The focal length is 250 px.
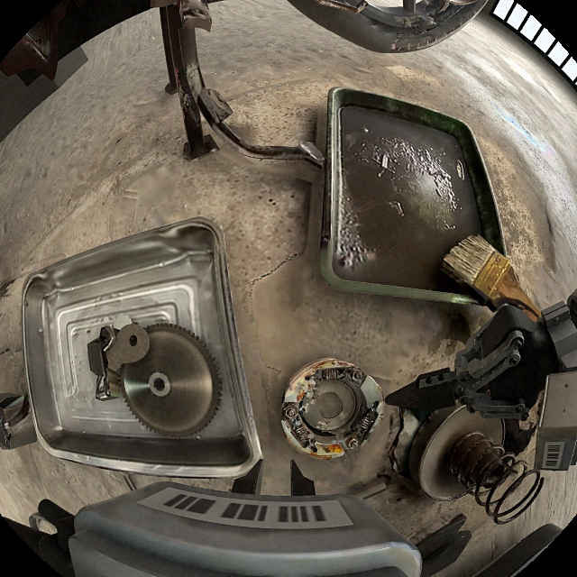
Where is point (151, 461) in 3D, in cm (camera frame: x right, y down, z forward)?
(-14.2, 17.8, 19.0)

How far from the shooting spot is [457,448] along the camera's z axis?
0.597 feet

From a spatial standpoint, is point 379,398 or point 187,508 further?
point 379,398

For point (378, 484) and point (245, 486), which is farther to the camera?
point (378, 484)

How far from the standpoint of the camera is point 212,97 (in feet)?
0.705

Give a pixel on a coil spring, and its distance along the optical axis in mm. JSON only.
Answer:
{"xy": [483, 475], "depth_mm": 124}

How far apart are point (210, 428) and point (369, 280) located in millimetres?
223

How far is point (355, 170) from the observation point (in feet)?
0.893

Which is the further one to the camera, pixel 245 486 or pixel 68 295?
pixel 68 295

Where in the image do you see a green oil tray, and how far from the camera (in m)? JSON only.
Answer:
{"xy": [385, 232], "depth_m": 0.256}

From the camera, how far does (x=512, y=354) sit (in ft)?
0.336

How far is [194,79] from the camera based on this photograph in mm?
176

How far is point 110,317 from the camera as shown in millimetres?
246

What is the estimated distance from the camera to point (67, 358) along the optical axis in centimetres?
23.4

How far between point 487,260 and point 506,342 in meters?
0.160

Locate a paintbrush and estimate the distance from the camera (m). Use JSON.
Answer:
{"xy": [471, 262], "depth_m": 0.224}

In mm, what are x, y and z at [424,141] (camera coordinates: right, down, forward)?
(198, -215, 287)

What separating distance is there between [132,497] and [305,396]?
0.227 metres

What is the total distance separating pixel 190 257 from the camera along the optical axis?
260mm

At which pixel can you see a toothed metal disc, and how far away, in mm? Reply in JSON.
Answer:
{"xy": [185, 353], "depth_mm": 229}

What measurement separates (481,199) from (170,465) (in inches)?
19.04
